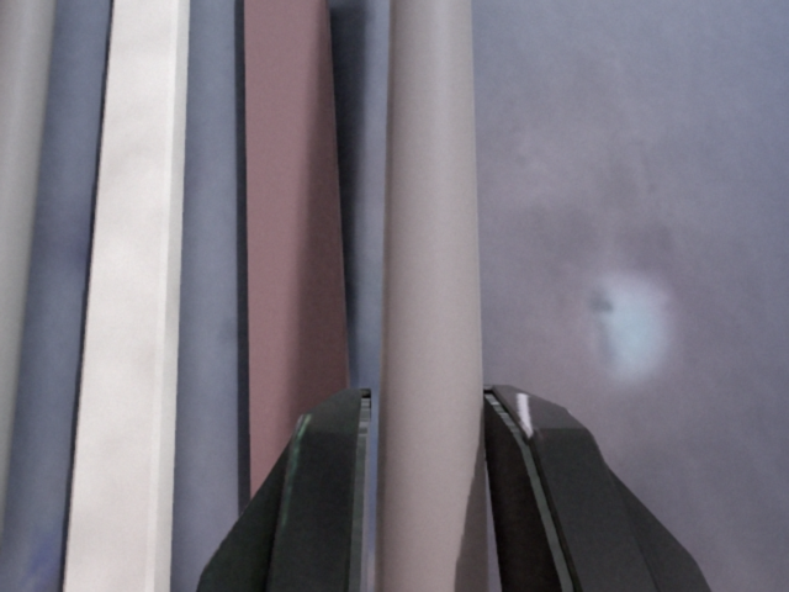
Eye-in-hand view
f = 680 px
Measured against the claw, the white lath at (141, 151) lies left.
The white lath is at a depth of 18.0 cm.
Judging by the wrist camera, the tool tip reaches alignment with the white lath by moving up.
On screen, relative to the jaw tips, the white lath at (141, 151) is higher.
